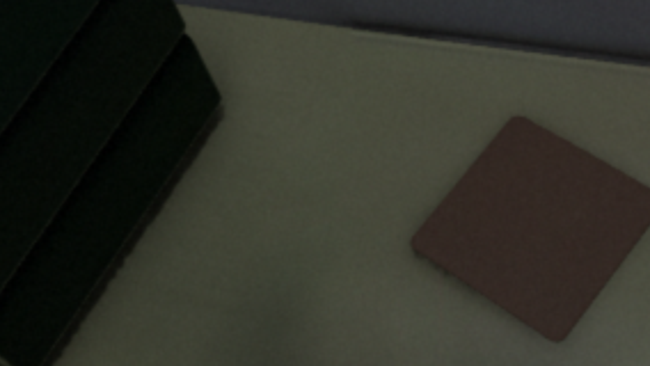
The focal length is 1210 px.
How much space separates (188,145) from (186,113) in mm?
24

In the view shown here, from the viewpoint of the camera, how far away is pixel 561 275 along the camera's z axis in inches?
24.74

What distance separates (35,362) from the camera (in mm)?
643

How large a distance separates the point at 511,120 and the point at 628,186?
7.4 centimetres

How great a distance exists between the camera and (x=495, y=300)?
0.63 metres

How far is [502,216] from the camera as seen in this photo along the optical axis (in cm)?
64.9

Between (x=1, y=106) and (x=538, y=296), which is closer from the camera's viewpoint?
(x=1, y=106)

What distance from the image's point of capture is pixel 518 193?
65.3 centimetres

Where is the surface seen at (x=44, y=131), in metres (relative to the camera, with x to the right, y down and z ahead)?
(-0.133, -0.025, 0.570)

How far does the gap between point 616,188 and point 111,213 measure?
270mm

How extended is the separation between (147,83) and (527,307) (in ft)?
0.76

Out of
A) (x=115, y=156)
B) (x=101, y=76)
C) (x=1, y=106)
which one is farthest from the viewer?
(x=115, y=156)

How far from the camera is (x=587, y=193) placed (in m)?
0.65

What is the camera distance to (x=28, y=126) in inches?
21.99

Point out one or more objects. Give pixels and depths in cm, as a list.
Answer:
- brown card (506, 207): 65.1 cm

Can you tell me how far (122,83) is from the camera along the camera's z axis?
611mm

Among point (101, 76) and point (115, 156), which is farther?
point (115, 156)

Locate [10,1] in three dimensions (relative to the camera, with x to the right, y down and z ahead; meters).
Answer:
(-0.135, -0.078, 0.513)
